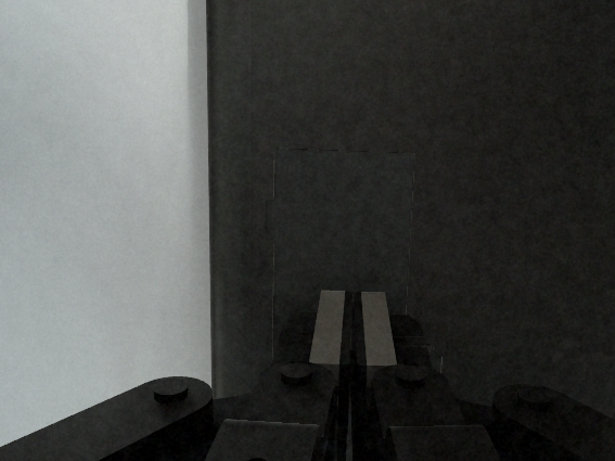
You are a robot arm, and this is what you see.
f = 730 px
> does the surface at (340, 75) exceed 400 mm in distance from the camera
no
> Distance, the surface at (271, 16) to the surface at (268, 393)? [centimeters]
~8.6 cm
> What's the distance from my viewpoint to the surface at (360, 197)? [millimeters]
~170 mm
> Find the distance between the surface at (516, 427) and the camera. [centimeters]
~10.3 cm
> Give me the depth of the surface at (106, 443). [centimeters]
~9.8 cm
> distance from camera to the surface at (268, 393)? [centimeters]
~11.0 cm
